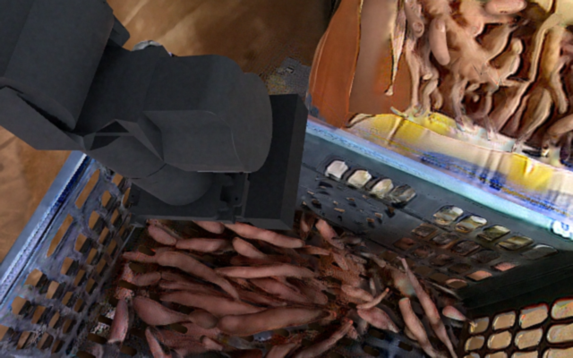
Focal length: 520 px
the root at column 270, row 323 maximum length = 5.0 in
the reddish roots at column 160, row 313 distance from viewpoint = 24.5 in
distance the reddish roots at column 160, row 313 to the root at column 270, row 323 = 5.3 in
